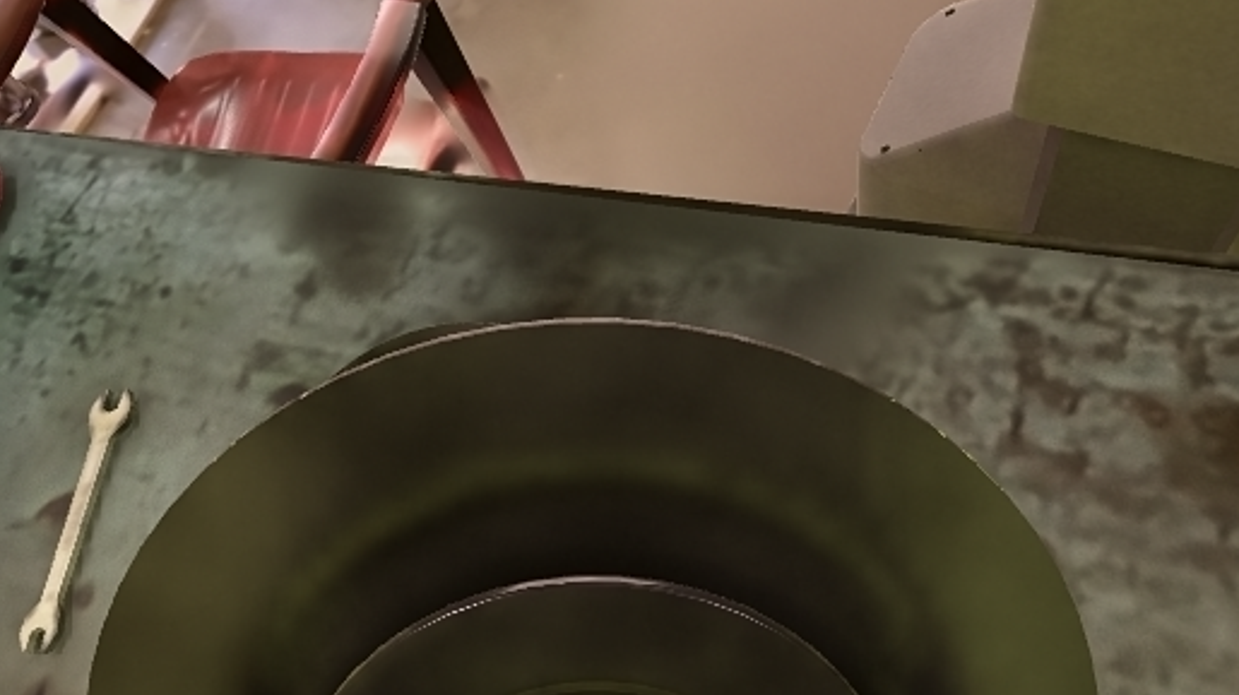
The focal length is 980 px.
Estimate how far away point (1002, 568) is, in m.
0.10
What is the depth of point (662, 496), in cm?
9.8
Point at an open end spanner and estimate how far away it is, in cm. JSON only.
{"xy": [49, 609], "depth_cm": 31.0}
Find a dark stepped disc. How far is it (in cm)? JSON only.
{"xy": [602, 595], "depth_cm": 9.2}
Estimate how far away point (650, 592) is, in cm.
9.2
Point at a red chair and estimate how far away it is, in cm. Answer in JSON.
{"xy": [246, 102], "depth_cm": 124.3}
